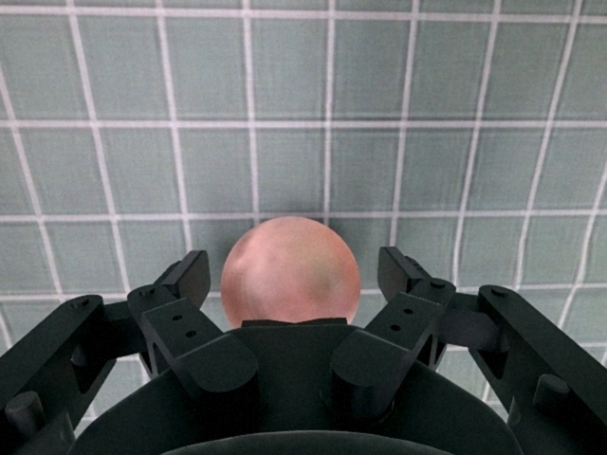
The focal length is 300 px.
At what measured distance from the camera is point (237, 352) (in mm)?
62

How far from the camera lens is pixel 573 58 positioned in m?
0.145

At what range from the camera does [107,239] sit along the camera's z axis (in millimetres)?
163

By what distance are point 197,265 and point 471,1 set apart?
0.569 feet

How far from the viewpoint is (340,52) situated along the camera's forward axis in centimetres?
14.0

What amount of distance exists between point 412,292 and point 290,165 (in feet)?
0.292

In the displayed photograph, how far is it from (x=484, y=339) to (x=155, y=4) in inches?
7.43

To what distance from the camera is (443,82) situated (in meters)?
0.146

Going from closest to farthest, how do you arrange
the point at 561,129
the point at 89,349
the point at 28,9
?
the point at 89,349, the point at 28,9, the point at 561,129

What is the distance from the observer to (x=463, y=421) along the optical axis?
5.5 centimetres

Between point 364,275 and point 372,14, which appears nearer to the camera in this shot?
point 372,14

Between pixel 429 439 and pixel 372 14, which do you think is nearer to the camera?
pixel 429 439

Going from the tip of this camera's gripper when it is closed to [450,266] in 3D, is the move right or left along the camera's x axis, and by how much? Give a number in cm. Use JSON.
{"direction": "right", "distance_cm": 9.2}

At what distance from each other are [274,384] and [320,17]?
0.490 ft

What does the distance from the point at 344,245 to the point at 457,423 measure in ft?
0.266

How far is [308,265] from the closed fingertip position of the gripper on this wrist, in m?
0.042

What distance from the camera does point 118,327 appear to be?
3.73 inches

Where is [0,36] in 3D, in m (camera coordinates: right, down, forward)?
(-0.136, -0.086, 0.133)

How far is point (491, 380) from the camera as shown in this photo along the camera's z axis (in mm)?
91

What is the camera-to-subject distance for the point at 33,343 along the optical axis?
7.6 cm

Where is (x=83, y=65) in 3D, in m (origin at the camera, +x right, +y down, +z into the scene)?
(-0.102, -0.075, 0.137)

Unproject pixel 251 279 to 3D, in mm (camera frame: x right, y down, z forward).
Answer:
(-20, 20, 113)

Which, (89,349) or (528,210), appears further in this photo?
(528,210)

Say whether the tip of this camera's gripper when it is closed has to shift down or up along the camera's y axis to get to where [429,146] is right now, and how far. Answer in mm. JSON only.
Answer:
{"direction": "up", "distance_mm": 60}

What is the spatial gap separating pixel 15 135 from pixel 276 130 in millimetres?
128

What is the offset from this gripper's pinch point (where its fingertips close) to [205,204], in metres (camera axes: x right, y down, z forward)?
(-0.048, -0.030, 0.005)

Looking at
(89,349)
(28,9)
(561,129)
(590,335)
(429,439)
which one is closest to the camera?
(429,439)
